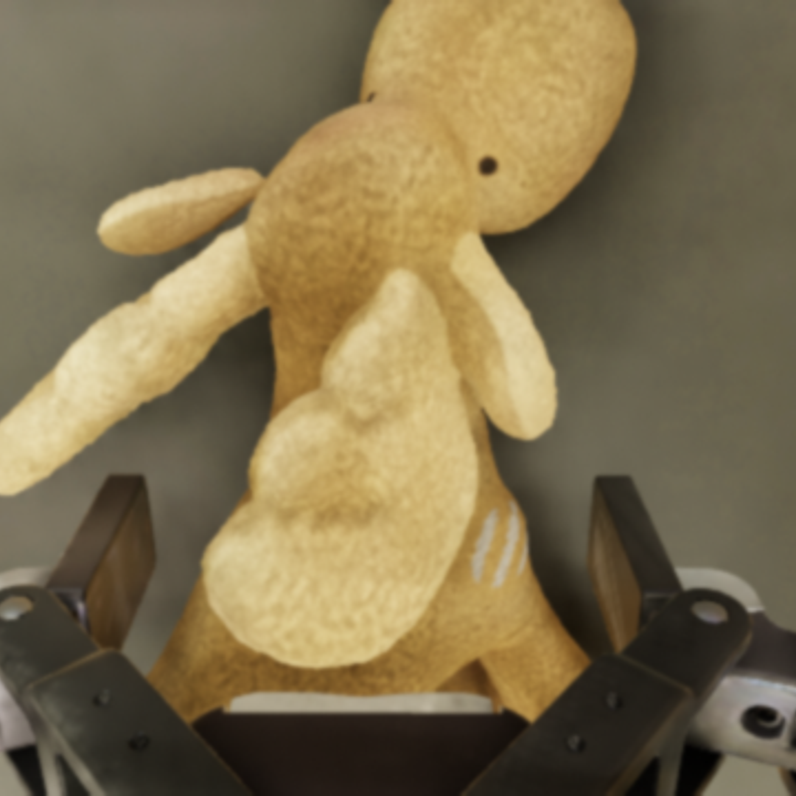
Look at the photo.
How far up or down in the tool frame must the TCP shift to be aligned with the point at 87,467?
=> down: 0.4 inches
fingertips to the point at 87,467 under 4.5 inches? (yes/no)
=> yes
